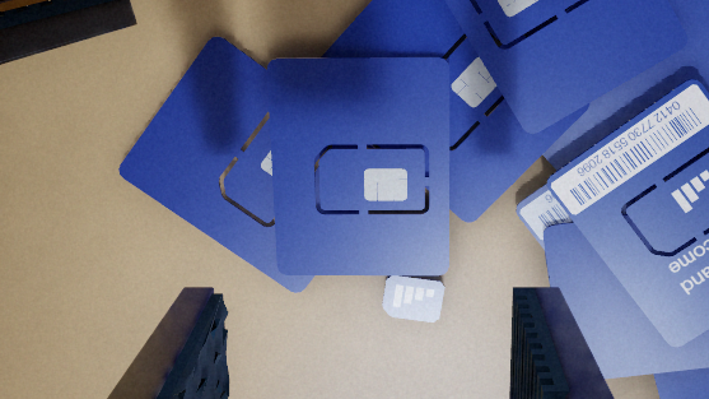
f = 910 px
shift to point the jaws at the blue sim card at pixel (392, 241) (centimeters; count left and down as positive)	[-0.3, -0.2]
estimated depth of the blue sim card at pixel (392, 241) (centimeters)	22.8
vertical gripper jog to the spot at pixel (676, 101) in wrist frame (centimeters; positive means down)	-3.9
the spot at pixel (676, 101) side-to-side offset from the gripper axis (centimeters; positive means left)	-7.0
